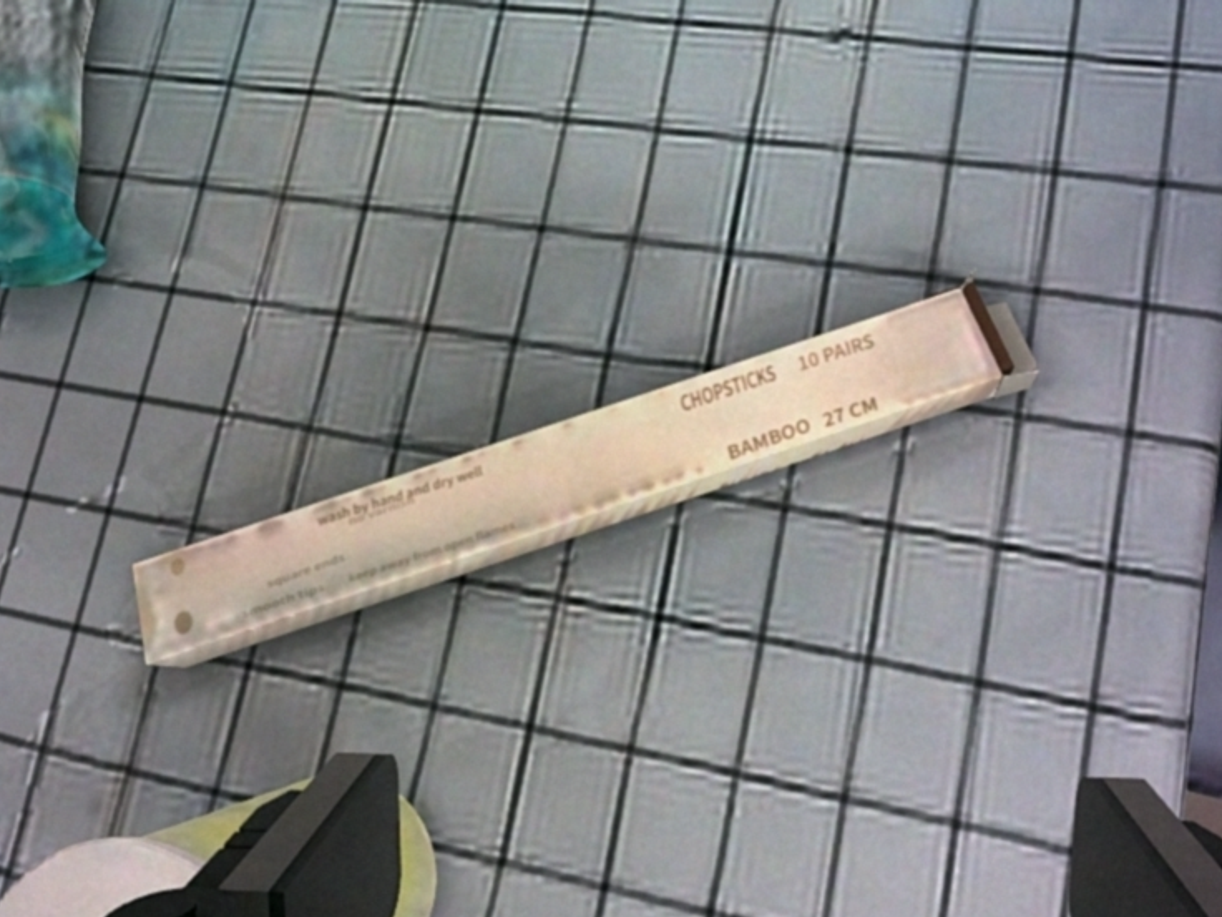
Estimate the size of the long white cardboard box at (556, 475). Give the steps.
True size ~ 33.2 cm
Edge pixels: (139, 614), (1016, 323)
Apparent size = sqrt((1016 - 139)**2 + (614 - 323)**2) = 924 px
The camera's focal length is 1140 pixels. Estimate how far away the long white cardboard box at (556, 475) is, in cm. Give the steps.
Depth = focal length * true size / apparent size = 1140 * 33.2 / 924 = 41.0 cm
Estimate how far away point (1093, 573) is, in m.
0.396
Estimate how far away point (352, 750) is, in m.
0.425
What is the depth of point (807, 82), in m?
0.450
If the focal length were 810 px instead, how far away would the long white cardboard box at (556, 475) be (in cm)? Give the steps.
Depth = focal length * true size / apparent size = 810 * 33.2 / 924 = 29.1 cm
